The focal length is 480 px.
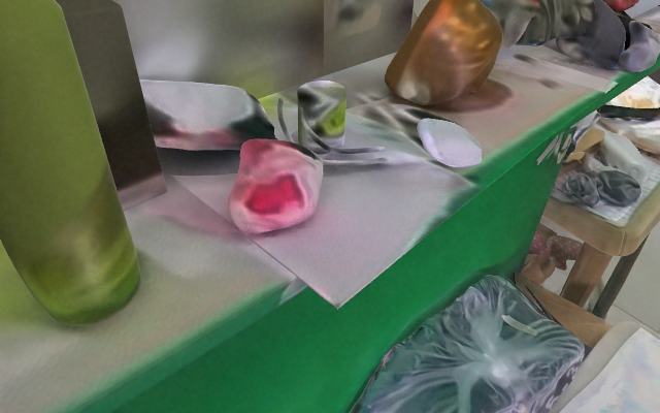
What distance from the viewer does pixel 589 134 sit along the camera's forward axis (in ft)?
3.389

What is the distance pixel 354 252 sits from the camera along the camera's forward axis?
337 mm

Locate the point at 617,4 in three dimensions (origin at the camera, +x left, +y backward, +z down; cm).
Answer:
(-37.2, -62.3, -26.1)

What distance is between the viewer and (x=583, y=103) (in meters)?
0.518

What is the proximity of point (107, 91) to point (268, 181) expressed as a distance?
0.122 metres

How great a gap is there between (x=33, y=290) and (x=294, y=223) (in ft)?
0.544

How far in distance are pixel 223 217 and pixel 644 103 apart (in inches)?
49.45

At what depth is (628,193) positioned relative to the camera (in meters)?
0.943

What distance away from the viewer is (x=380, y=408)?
75.2 cm

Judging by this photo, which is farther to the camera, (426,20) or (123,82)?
(426,20)

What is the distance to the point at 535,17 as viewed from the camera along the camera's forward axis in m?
0.566

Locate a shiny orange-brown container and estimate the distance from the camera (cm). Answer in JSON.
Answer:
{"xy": [429, 58], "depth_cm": 48.9}

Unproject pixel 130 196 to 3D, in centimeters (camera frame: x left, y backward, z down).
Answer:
(15.4, -37.0, -0.8)

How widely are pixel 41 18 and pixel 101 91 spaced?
12.3cm

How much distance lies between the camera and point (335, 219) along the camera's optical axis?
36.4 cm

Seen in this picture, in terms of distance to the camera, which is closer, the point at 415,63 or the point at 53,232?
the point at 53,232

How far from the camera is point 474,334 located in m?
0.812

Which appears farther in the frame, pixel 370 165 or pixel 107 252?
pixel 370 165

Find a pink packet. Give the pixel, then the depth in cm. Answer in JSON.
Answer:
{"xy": [293, 180], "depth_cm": 35.5}
